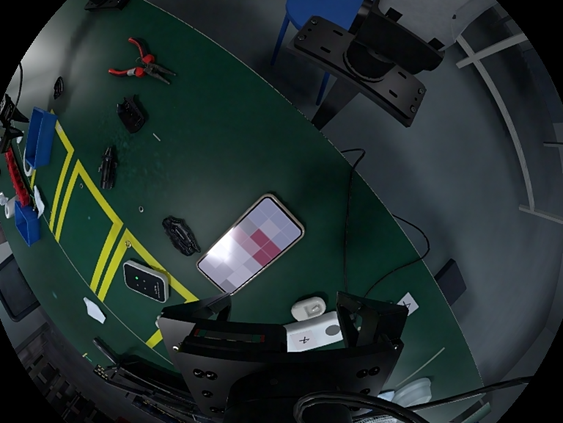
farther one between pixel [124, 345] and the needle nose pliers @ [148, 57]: pixel [124, 345]
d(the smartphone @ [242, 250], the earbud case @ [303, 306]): 0.13m
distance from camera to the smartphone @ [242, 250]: 0.29m
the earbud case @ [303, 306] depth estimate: 0.30m
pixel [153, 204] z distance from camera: 0.29m
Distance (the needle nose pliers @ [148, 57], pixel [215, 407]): 0.43m
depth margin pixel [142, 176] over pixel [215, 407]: 0.21m
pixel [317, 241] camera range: 0.30m
